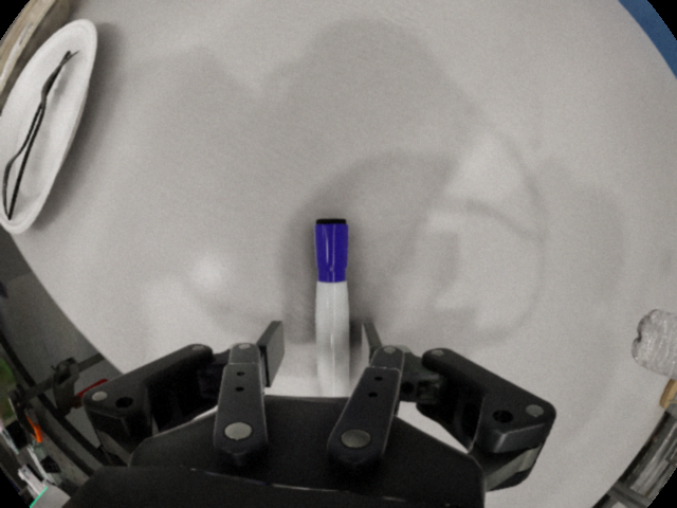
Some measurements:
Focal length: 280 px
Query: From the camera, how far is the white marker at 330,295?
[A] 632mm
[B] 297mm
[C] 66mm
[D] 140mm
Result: [D] 140mm
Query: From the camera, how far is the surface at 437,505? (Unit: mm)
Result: 19mm
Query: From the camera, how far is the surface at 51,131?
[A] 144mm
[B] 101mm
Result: [A] 144mm
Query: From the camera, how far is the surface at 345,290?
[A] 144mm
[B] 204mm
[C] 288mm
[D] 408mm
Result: [A] 144mm
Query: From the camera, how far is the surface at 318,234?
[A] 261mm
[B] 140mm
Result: [B] 140mm
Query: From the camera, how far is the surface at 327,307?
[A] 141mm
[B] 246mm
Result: [A] 141mm
